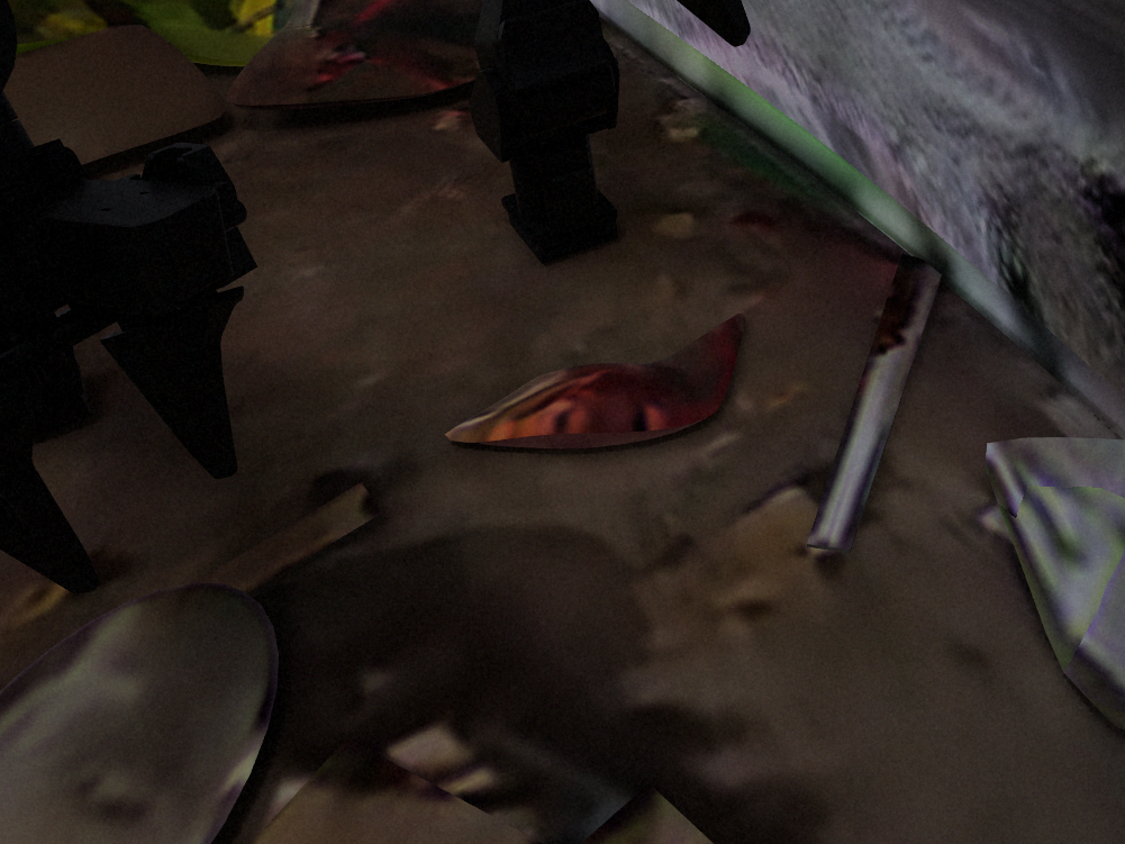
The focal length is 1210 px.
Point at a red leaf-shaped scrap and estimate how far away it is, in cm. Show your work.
Pixel: (689, 374)
Opposite edges: (480, 443), (734, 364)
Size in the image = √((734 - 480)² + (443 - 364)²) = 266 px
True size ≈ 16.0 cm
Distance = focal length × true size / size in the image = 1210 × 16.0 / 266 = 72.8 cm
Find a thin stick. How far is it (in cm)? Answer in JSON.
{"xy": [879, 414], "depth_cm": 70.4}
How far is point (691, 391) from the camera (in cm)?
70.6
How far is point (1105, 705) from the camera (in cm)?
53.6
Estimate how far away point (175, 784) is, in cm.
54.9
